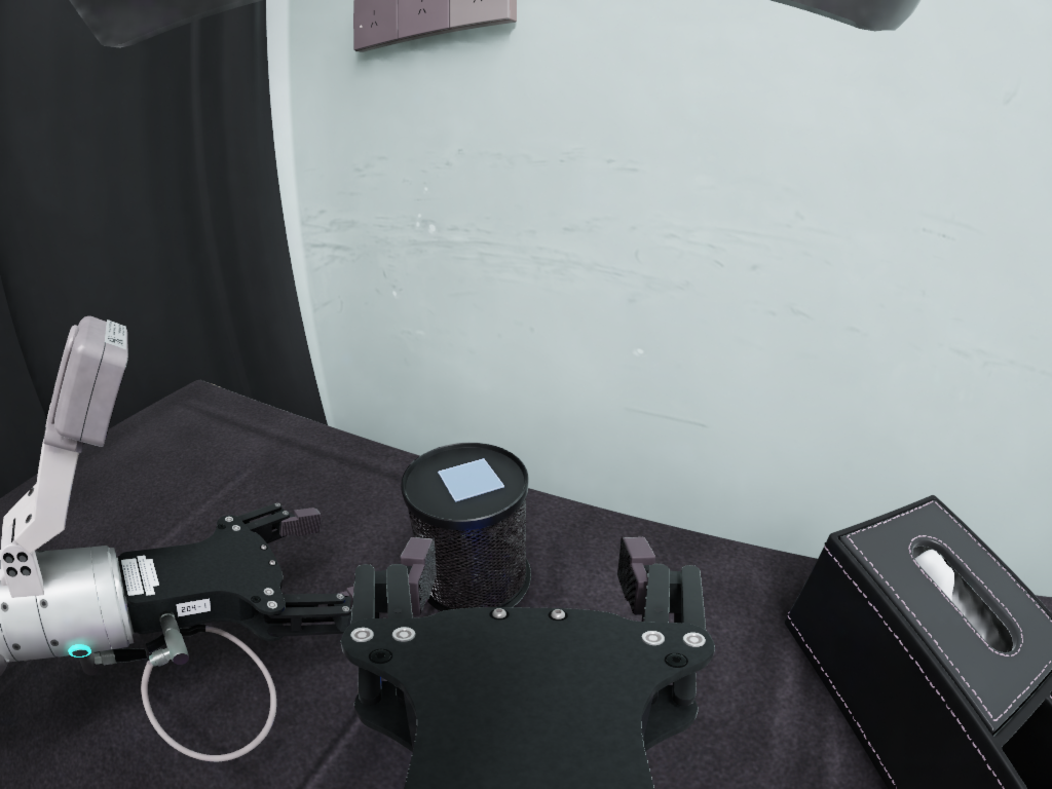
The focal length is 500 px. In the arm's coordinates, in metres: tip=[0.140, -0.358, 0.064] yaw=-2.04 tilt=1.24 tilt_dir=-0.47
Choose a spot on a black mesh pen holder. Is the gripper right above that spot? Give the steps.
Black mesh pen holder: at (470, 471)
Spot straight below the gripper: (527, 692)
Gap right in the picture ≈ -0.038 m
Gap up in the picture ≈ 0.142 m
Picture right, in the arm's axes = (cos(yaw), sin(yaw)) = (cos(-2.04), sin(-2.04)) = (-0.452, -0.892)
Picture up, in the arm's axes = (-sin(yaw), cos(yaw)) = (0.892, -0.452)
Move = gap right * picture right + gap up * picture up = -0.038 * (-0.452, -0.892) + 0.142 * (0.892, -0.452) = (0.144, -0.030) m
Target = tip + move = (0.140, -0.358) + (0.144, -0.030) = (0.284, -0.388) m
Length of the move = sqrt(0.144^2 + (-0.030)^2) = 0.147 m
Lined up (within 0.02 m)? 0.147 >= 0.02, so no
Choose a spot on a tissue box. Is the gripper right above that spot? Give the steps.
Tissue box: at (881, 546)
Spot straight below the gripper: (527, 692)
Gap right in the picture ≈ 0.229 m
Gap up in the picture ≈ 0.048 m
Picture right, in the arm's axes = (cos(yaw), sin(yaw)) = (cos(-2.04), sin(-2.04)) = (-0.452, -0.892)
Picture up, in the arm's axes = (-sin(yaw), cos(yaw)) = (0.892, -0.452)
Move = gap right * picture right + gap up * picture up = 0.229 * (-0.452, -0.892) + 0.048 * (0.892, -0.452) = (-0.061, -0.226) m
Target = tip + move = (0.140, -0.358) + (-0.061, -0.226) = (0.079, -0.584) m
Length of the move = sqrt((-0.061)^2 + (-0.226)^2) = 0.234 m
Lined up (within 0.02 m)? 0.234 >= 0.02, so no
